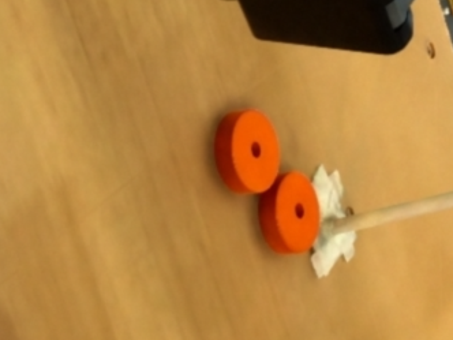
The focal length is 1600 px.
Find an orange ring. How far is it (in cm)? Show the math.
Location: (244, 135)
Opposite edges: (246, 109), (246, 193)
Span in the image = 193 - 109 = 84 px
Actual span ≈ 3.7 cm
Distance = focal length · actual span / span in the image = 1600 · 3.7 / 84 = 70.5 cm
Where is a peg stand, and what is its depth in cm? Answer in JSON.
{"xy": [330, 231], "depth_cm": 75.4}
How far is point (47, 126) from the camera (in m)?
0.607
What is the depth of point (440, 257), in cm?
85.4
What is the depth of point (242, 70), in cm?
72.4
